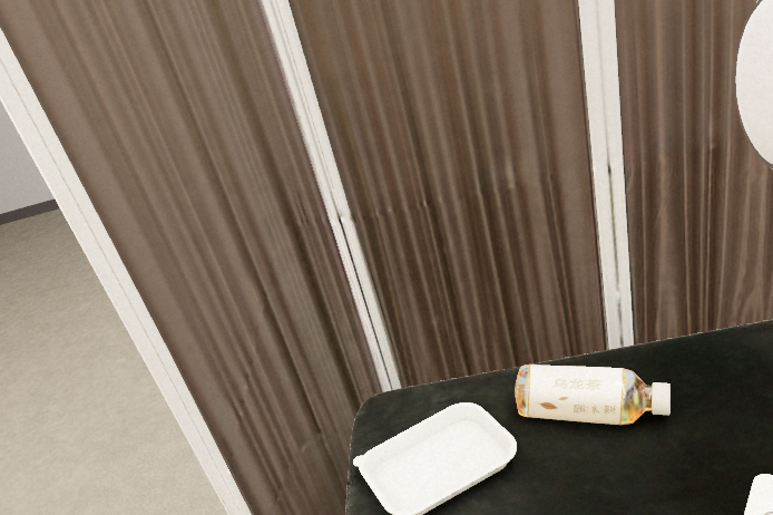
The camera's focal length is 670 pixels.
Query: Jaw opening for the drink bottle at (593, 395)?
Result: Looks like 70 mm.
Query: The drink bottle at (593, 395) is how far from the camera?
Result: Its depth is about 838 mm.
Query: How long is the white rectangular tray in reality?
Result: Estimated 192 mm.
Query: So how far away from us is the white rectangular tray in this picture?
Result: 871 mm.
